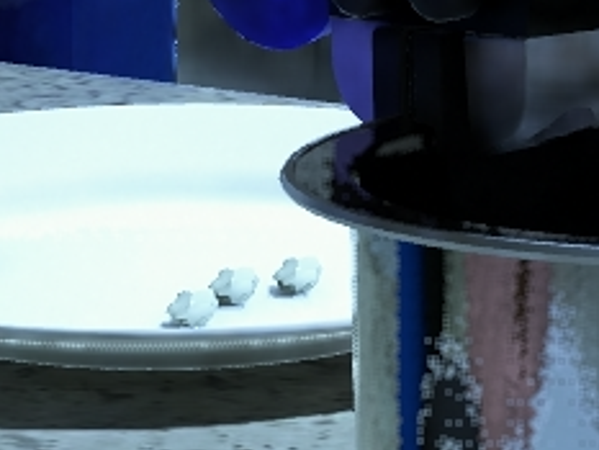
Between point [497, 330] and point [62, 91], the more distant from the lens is point [62, 91].
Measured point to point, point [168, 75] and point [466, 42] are 0.814 meters apart.
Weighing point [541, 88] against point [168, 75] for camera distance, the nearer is point [541, 88].
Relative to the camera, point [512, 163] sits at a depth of 0.399 meters.
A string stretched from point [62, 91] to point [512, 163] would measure 0.685 meters.
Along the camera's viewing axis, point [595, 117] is 0.395 meters out.
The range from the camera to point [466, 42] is 0.394 meters.
